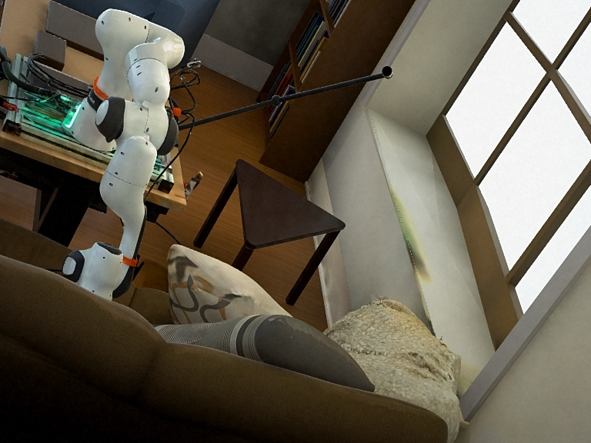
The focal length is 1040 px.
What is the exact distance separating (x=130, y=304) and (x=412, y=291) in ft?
4.087

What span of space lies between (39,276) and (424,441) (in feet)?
2.992

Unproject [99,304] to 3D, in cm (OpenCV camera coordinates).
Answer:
(-40.4, 17.2, 214.9)

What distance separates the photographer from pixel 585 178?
11.793 feet

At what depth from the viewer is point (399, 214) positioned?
4251 mm

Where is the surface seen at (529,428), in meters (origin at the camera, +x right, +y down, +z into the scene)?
(0.629, 0.558, 2.804)

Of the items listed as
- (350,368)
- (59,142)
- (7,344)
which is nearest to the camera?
(7,344)

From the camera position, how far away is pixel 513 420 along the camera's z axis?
9.476 ft

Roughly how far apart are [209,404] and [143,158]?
0.700m

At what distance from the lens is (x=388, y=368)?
9.006 feet

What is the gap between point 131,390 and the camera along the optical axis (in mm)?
2147

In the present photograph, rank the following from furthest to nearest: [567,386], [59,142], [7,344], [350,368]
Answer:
[59,142]
[567,386]
[350,368]
[7,344]

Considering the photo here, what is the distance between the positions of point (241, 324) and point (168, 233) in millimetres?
2066

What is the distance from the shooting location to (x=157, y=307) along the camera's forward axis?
299.9 centimetres

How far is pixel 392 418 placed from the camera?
230.1 centimetres

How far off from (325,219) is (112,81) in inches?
60.47

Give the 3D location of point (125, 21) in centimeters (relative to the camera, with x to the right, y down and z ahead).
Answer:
(-45.9, -53.8, 280.6)

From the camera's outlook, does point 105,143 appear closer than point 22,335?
No

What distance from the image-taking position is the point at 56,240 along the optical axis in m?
3.060

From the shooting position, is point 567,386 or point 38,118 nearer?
point 567,386

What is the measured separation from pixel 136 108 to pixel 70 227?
0.568m

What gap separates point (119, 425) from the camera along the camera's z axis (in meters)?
2.200

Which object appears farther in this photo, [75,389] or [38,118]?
[38,118]
